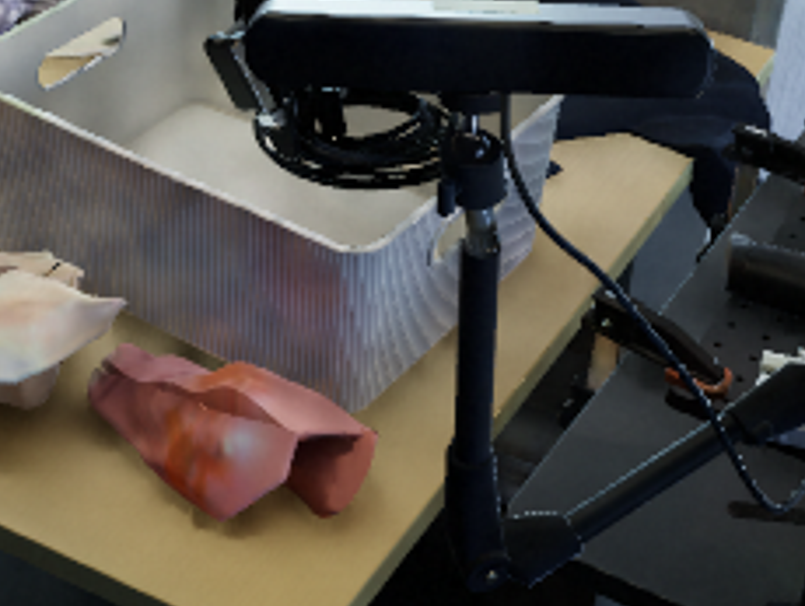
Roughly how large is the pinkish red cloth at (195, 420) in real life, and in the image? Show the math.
True size ≈ 20.3 cm
Edges: (94, 370), (353, 499)
Apparent size = √((353 - 94)² + (499 - 370)²) = 289 px
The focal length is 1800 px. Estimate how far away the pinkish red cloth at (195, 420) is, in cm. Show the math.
Distance from the camera = focal length · true size / apparent size = 1800 · 20.3 / 289 = 126.4 cm
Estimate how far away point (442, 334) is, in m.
1.355
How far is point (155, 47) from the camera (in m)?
1.536
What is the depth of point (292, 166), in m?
1.301
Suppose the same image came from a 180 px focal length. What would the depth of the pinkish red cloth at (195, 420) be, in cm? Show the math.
Distance from the camera = focal length · true size / apparent size = 180 · 20.3 / 289 = 12.6 cm
